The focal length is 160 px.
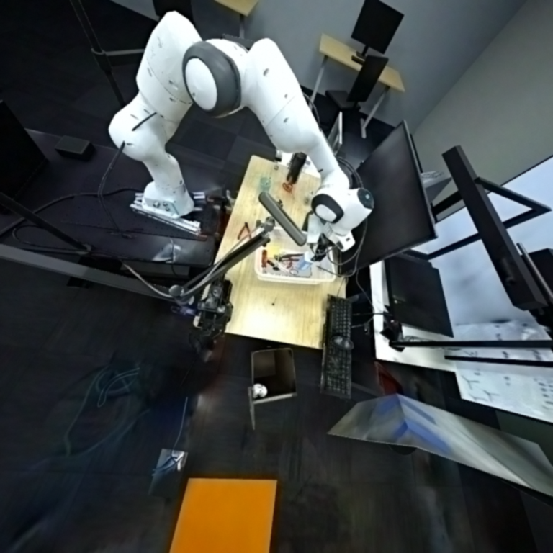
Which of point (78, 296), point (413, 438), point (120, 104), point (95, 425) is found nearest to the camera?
point (413, 438)

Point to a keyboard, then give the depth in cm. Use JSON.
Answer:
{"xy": [335, 322], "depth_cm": 79.5}

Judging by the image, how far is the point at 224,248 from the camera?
33.90 inches

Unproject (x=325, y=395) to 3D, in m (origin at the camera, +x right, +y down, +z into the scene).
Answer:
(0.443, 1.070, 1.445)

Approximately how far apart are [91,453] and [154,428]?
342mm

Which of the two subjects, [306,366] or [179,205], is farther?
[306,366]

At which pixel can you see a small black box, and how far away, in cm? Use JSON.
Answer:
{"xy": [75, 144], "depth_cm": 83.2}

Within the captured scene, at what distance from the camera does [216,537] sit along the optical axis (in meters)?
1.013

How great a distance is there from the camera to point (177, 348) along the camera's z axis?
4.301ft

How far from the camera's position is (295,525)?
111.3 centimetres

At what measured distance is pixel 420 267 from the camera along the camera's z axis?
0.969m

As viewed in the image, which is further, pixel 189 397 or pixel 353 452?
pixel 353 452

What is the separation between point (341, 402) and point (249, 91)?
6.577ft

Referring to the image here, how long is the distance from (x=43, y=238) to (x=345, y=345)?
138.7 centimetres

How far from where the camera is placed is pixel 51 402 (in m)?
1.052

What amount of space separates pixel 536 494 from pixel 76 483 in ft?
8.224

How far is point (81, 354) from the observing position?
1.165 m

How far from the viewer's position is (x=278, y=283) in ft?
2.828

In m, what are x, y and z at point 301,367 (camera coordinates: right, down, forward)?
(0.228, 0.838, 1.480)
